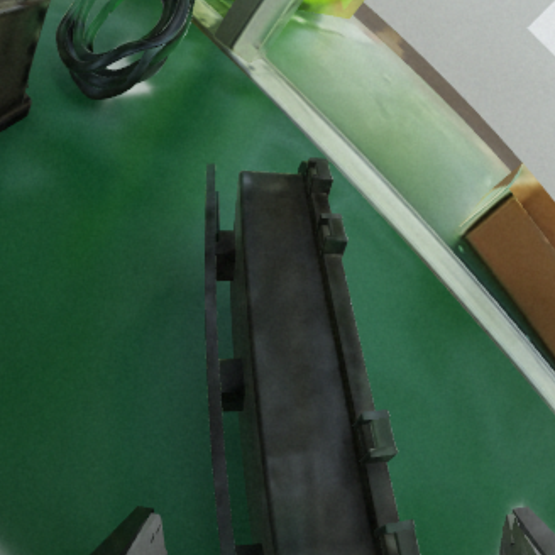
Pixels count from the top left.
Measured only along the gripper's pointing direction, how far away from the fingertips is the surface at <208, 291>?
54 millimetres ahead.
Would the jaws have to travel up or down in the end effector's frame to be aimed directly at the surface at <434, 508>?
Move down.
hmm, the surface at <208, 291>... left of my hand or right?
Hmm, left.
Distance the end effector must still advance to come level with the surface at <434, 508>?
Still 150 millimetres.
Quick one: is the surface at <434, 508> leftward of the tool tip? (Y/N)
N
